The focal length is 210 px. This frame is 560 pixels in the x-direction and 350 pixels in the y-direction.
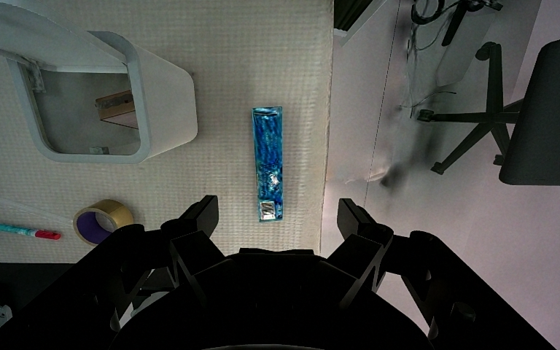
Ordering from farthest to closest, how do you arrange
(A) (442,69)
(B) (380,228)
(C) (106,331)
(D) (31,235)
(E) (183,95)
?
(A) (442,69), (D) (31,235), (E) (183,95), (B) (380,228), (C) (106,331)

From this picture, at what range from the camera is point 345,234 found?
0.13 meters

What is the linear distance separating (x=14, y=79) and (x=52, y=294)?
1.019 feet

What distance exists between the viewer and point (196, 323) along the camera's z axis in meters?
0.06

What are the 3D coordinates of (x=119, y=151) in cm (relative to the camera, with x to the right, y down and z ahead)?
(-23.8, -3.5, 30.7)

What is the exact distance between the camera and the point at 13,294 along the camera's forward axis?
55.0 cm

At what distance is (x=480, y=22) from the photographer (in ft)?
3.06

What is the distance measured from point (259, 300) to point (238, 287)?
0.42 inches

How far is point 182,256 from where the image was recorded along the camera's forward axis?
0.233 ft

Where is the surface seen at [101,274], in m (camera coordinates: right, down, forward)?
(-0.060, 0.034, 0.070)

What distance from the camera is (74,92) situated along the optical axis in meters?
0.29

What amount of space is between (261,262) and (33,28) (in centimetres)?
26.6

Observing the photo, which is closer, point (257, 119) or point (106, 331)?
point (106, 331)

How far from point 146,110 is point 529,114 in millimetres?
1018

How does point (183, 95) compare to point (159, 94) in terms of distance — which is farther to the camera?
point (183, 95)

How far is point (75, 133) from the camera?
29.3 cm

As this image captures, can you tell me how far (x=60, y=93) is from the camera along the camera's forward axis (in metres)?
0.27
